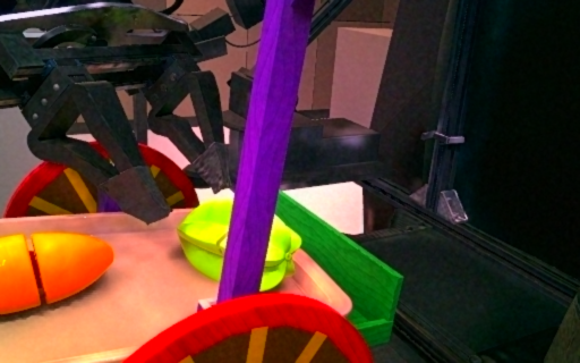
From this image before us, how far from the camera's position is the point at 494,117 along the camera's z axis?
0.55 meters

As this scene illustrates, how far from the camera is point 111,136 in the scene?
275mm

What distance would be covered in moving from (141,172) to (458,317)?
0.988ft

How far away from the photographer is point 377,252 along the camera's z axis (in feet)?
1.82

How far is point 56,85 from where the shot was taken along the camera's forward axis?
27.3 centimetres

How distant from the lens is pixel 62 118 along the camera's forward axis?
288 millimetres

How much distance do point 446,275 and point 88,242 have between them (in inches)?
14.07

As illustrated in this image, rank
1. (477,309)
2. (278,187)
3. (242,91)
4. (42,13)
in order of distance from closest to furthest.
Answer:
(278,187) < (42,13) < (477,309) < (242,91)

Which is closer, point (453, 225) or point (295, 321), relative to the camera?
point (295, 321)

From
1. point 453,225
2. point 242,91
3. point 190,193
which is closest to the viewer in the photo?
point 190,193

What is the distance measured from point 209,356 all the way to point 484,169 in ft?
1.45

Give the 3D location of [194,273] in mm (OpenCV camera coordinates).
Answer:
(-56, 54, 317)

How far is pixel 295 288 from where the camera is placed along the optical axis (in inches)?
12.52

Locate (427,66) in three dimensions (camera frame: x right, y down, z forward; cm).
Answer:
(17.8, -14.8, 70.3)

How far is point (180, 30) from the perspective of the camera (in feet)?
1.26

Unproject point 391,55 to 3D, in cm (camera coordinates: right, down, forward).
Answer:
(14.2, -17.7, 76.2)

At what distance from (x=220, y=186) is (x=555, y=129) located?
12.59 inches

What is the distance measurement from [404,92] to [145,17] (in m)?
0.48

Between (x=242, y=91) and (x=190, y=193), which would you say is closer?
(x=190, y=193)

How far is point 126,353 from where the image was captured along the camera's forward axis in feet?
0.73

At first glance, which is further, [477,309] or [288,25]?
[477,309]

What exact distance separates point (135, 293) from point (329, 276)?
0.375 feet

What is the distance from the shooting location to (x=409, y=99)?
740 mm
